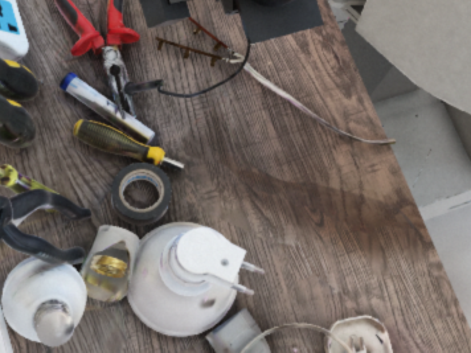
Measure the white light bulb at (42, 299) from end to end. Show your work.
Actual size ≈ 6.0 cm
Endpoints: (4, 286), (83, 313)
Apparent size = √((83 − 4)² + (313 − 286)²) = 83 px
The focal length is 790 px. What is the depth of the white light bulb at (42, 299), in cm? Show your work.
Depth = focal length × actual size ÷ apparent size = 790 × 6.0 ÷ 83 = 57.1 cm
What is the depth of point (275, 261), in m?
0.67
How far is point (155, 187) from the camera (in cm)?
67.7
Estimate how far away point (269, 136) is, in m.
0.72
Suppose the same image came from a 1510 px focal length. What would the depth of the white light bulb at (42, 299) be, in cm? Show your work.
Depth = focal length × actual size ÷ apparent size = 1510 × 6.0 ÷ 83 = 109.2 cm
